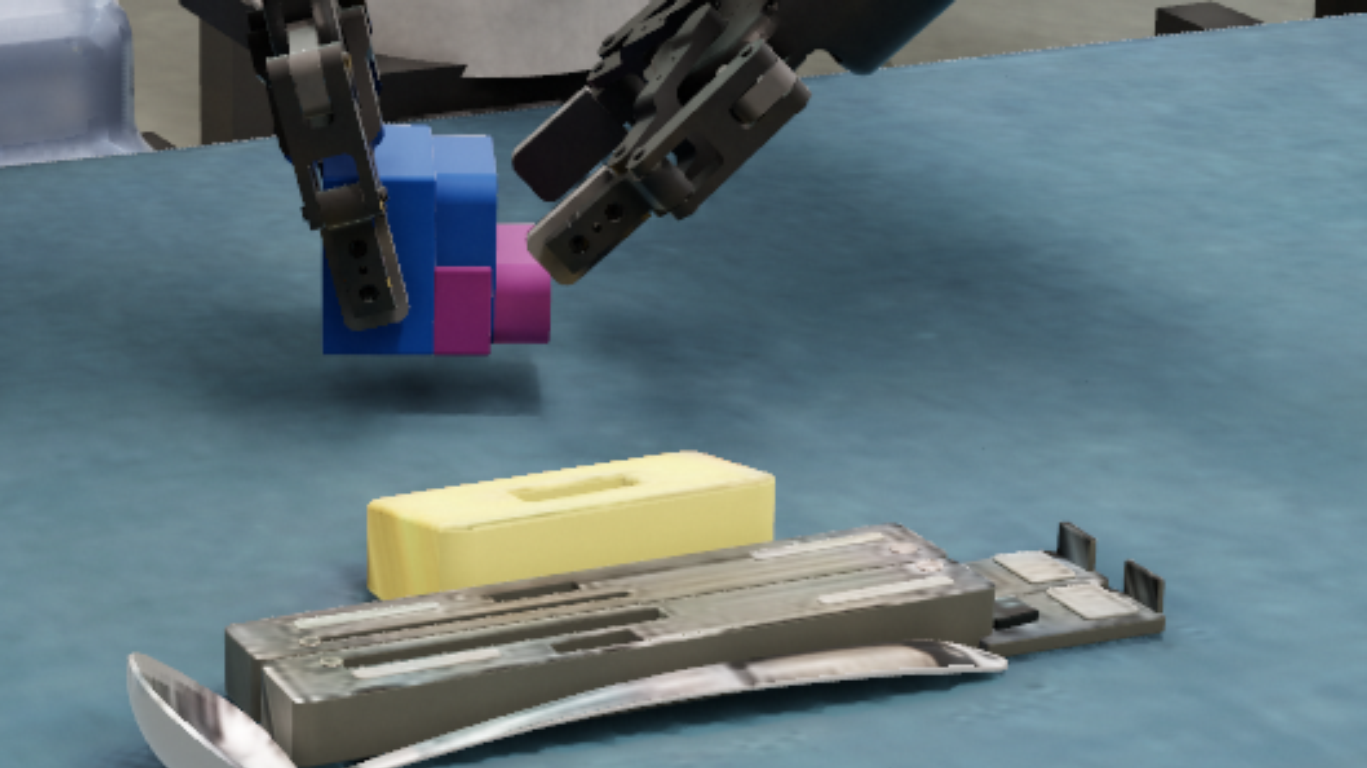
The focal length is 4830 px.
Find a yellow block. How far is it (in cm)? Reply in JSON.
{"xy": [562, 508], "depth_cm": 142.2}
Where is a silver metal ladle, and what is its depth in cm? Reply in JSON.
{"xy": [182, 707], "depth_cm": 134.0}
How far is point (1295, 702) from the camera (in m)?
1.395
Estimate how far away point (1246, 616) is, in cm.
145.7
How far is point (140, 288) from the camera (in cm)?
174.1
